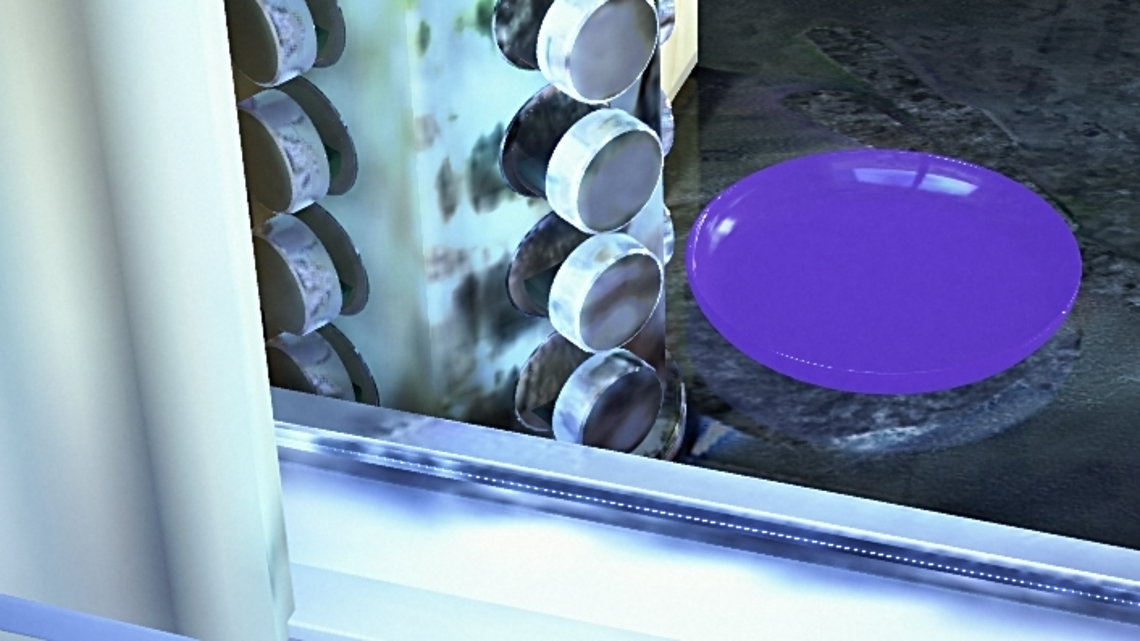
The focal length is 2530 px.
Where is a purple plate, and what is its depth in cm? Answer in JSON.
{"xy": [982, 276], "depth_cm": 120.7}
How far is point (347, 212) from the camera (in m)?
0.975
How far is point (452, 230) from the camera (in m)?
0.957
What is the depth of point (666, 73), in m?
1.318
